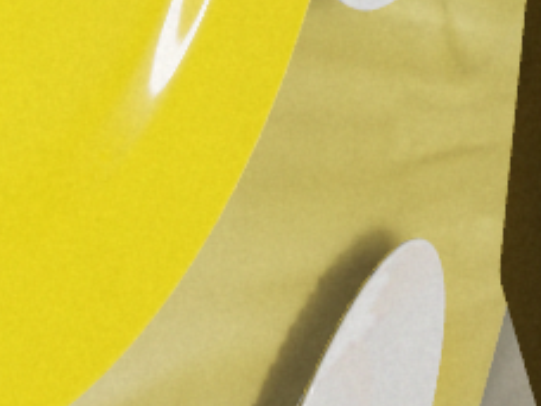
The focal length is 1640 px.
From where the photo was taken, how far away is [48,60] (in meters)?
0.200

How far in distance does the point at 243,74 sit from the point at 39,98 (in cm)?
4.5

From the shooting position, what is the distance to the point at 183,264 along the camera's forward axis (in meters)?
0.232

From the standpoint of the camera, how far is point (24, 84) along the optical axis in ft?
0.645

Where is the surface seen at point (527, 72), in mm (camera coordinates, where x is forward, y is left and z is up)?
(80, -12, 6)

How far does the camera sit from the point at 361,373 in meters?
0.439

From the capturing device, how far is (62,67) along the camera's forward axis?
0.204m

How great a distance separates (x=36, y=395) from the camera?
0.668 feet

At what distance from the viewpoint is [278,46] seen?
0.243 m

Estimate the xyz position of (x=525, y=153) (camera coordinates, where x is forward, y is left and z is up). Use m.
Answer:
(0.080, -0.012, 0.002)

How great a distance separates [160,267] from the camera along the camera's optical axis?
8.94 inches

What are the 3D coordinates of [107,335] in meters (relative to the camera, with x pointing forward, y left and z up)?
(0.217, 0.022, -0.018)

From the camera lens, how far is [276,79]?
244mm
